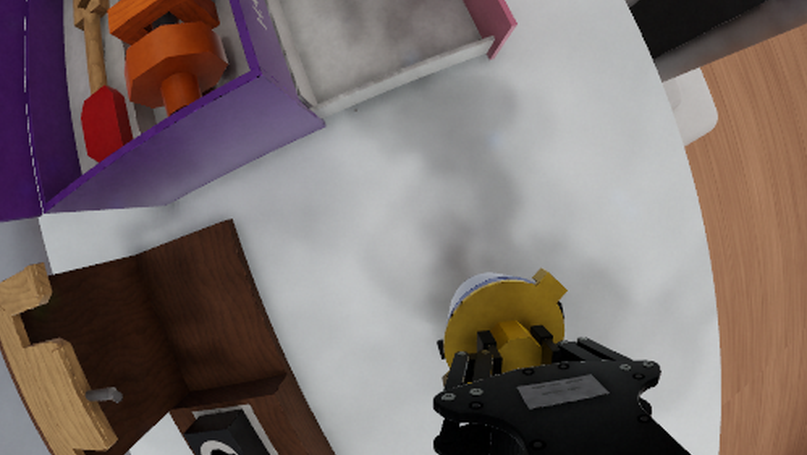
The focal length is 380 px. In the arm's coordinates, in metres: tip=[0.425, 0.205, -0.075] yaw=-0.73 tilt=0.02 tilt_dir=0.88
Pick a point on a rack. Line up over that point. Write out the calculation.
Rack: at (133, 369)
Spot straight below the gripper: (503, 333)
Gap right in the image ≈ -0.240 m
Gap up in the image ≈ -0.033 m
Image right, in the arm's axes = (cos(yaw), sin(yaw)) = (cos(-0.73), sin(-0.73)) = (0.745, -0.667)
Image up, in the arm's axes = (-sin(yaw), cos(yaw)) = (0.667, 0.745)
Move = gap right × image right + gap up × image up = -0.240 × (0.745, -0.667) + (-0.033) × (0.667, 0.745) = (-0.201, 0.135) m
New position = tip + move = (0.425, 0.205) + (-0.201, 0.135) = (0.224, 0.340) m
Length of the move = √((-0.201)² + 0.135²) = 0.242 m
Lined up to begin with (within 0.02 m)? 0.242 ≥ 0.02, so no
